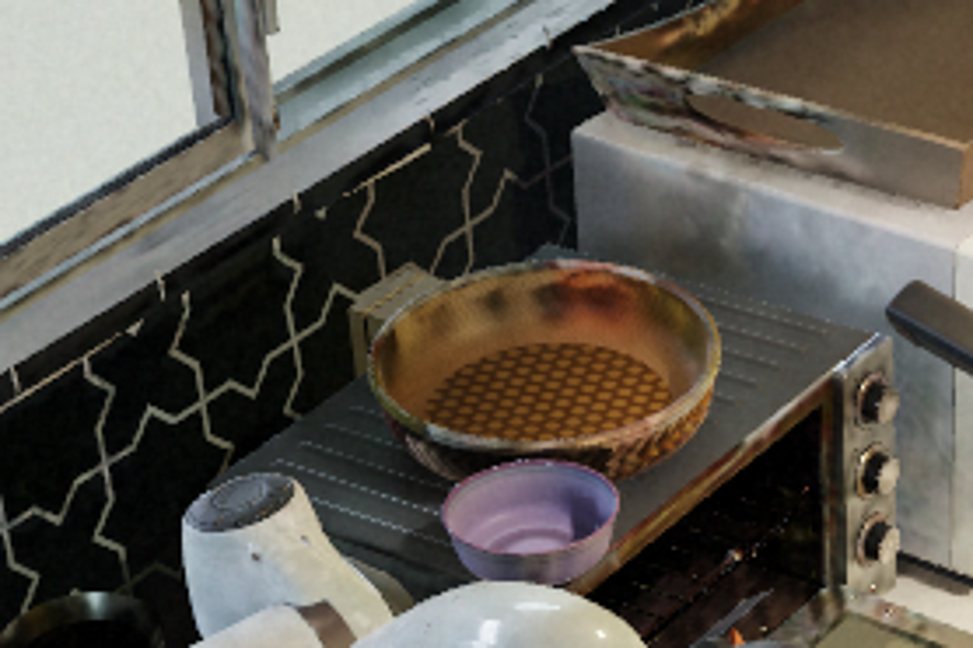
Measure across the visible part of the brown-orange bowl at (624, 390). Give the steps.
Actual size ≈ 24.7 cm
Opposite edges: (368, 371), (717, 371)
Apparent size = 717 − 368 = 349 px
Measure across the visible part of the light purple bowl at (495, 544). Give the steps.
Actual size ≈ 11.6 cm
Opposite edges: (441, 521), (615, 521)
Apparent size = 615 − 441 = 174 px
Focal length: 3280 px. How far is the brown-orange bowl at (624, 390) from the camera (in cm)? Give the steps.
Distance from the camera = focal length × actual size ÷ apparent size = 3280 × 24.7 ÷ 349 = 232.1 cm
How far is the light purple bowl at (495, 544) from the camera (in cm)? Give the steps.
Distance from the camera = focal length × actual size ÷ apparent size = 3280 × 11.6 ÷ 174 = 218.7 cm
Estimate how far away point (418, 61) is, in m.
2.66
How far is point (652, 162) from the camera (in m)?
2.57
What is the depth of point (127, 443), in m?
2.44
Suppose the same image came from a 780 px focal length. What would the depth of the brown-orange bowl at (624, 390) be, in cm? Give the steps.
Distance from the camera = focal length × actual size ÷ apparent size = 780 × 24.7 ÷ 349 = 55.2 cm
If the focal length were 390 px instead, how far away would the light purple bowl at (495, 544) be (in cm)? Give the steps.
Distance from the camera = focal length × actual size ÷ apparent size = 390 × 11.6 ÷ 174 = 26.0 cm
